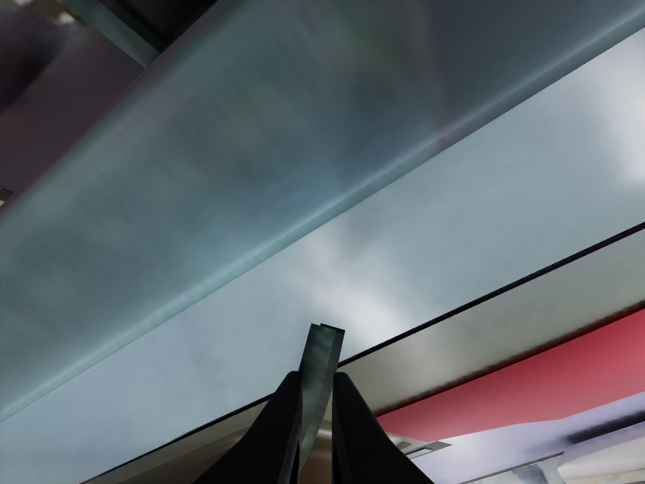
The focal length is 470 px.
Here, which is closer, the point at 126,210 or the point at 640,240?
the point at 126,210

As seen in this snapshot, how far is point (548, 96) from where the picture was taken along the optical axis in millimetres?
99

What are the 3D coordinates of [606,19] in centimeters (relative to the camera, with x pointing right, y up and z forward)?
(5.3, 4.2, 8.8)

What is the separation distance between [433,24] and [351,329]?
0.109 meters

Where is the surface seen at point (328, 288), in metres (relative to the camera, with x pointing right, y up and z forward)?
(0.002, -0.014, 0.145)

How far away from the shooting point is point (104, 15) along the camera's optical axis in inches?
29.82

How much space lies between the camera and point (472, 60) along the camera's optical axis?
0.308 ft

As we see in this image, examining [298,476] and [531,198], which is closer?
[298,476]

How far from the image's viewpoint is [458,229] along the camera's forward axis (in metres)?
0.133

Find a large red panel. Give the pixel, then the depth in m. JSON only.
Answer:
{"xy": [516, 391], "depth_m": 0.269}

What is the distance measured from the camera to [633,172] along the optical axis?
12.7 centimetres

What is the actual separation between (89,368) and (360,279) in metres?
0.096

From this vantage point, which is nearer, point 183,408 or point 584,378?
point 183,408

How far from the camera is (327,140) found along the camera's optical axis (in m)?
0.106

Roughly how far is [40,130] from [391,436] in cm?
95.7

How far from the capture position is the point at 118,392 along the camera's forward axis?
0.177 metres

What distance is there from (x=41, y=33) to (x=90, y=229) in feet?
2.850

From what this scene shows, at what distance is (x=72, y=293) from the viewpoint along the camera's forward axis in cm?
13.9
